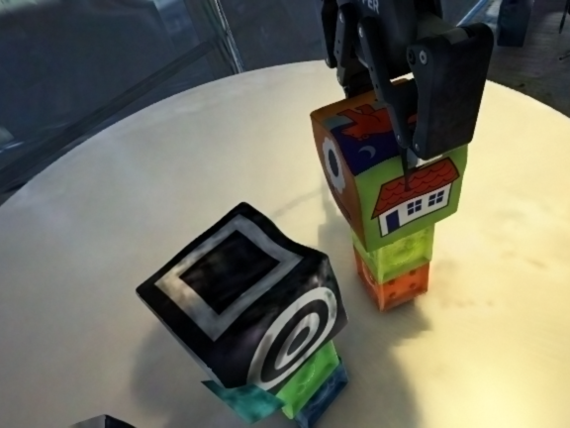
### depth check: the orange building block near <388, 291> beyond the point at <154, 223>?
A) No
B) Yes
A

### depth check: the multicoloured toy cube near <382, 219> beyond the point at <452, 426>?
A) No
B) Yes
A

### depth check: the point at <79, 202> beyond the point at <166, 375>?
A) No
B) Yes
B

